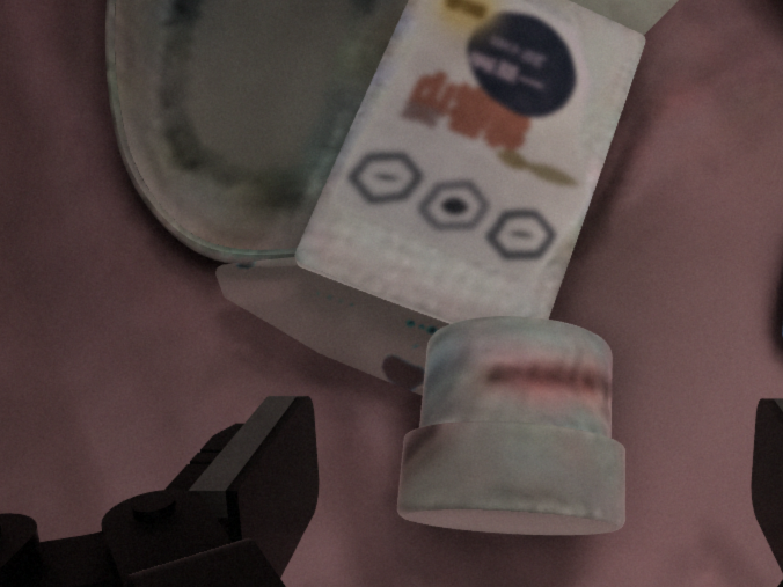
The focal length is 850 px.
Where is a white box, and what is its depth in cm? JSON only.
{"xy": [484, 56], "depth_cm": 24.7}
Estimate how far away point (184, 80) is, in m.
0.253
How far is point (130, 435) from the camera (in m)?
0.237
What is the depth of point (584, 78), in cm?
25.2
